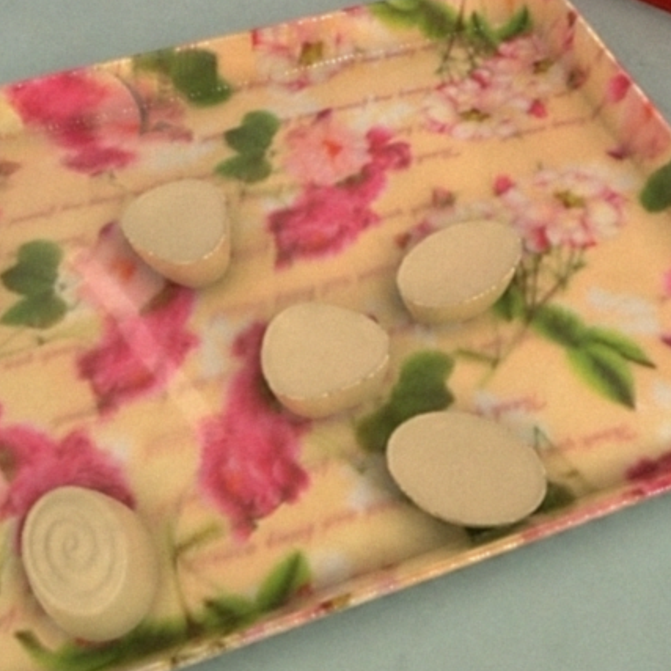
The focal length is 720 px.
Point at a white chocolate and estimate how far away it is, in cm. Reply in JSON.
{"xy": [96, 547], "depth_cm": 16.8}
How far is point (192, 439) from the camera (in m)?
0.198
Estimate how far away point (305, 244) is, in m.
0.231
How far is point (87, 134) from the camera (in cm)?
25.7
